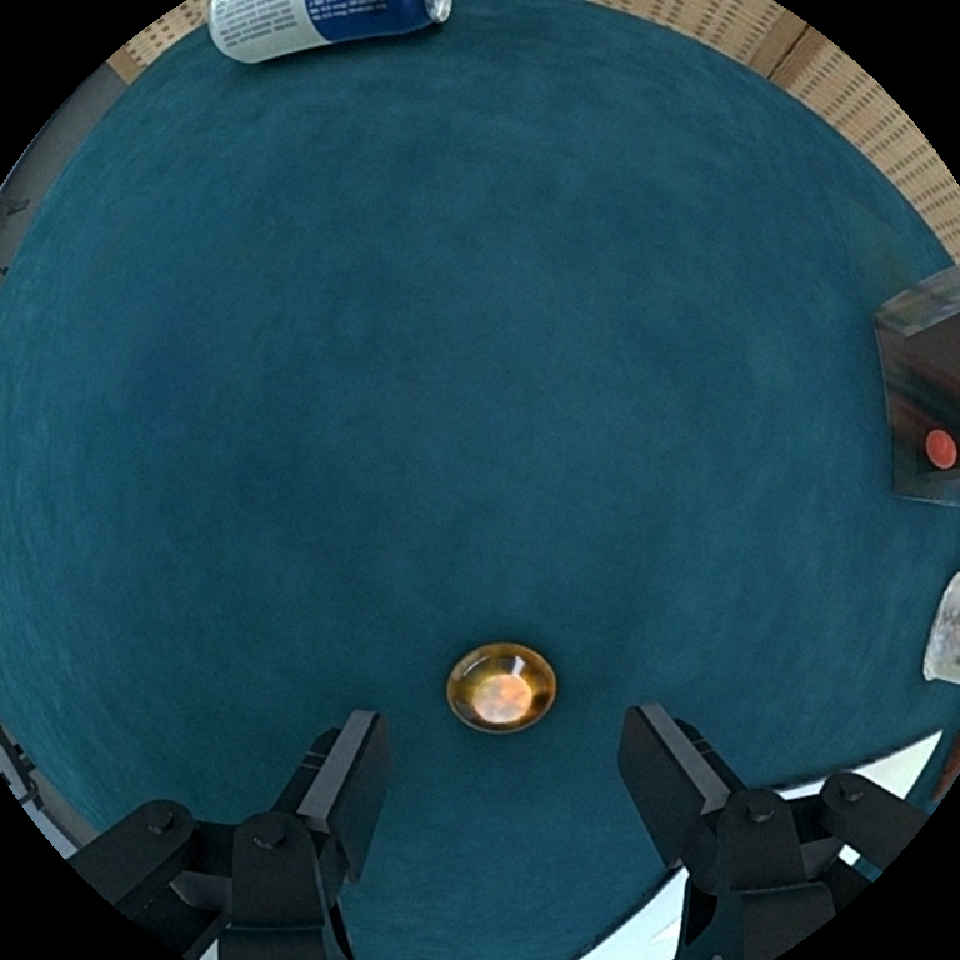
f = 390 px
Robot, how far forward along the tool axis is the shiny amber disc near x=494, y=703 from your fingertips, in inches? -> About 0.7in.
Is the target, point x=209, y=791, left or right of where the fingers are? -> left
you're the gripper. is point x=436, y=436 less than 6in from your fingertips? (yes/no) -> yes
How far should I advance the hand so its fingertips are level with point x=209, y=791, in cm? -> Around 2.8cm forward.
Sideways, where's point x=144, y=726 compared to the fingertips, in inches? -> 6.3in to the left or so.
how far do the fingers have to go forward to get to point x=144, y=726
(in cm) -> Roughly 2.8cm.
